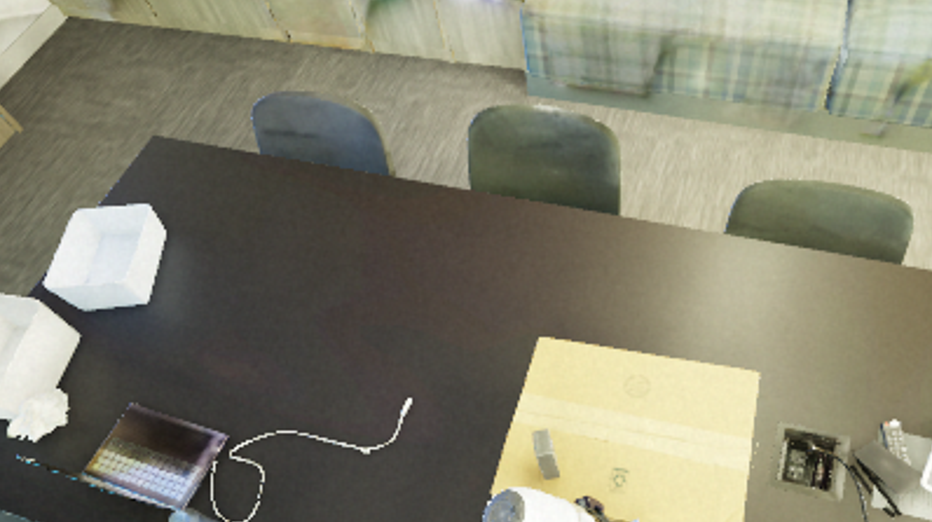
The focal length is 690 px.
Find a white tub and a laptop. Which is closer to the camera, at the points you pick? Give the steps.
White tub: at (97, 275), depth ≈ 198.1 cm
Laptop: at (179, 466), depth ≈ 167.2 cm
Comparison: 167.2 < 198.1
Closer to the camera: laptop
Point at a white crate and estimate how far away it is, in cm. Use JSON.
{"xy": [15, 333], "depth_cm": 190.4}
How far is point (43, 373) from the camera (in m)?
1.78
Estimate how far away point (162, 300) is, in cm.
194.1
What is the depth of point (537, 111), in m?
2.10
